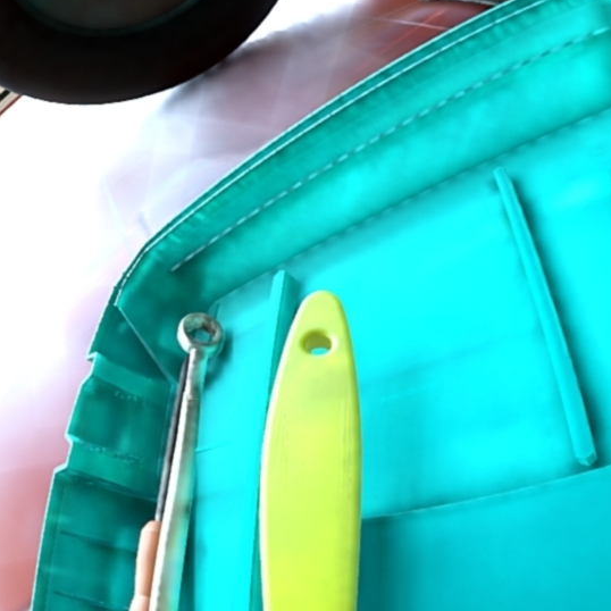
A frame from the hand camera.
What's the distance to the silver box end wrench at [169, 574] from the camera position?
About 11.9 centimeters.
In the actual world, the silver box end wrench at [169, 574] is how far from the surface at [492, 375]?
About 11.3 centimeters.
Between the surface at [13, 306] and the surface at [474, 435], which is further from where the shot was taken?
The surface at [13, 306].
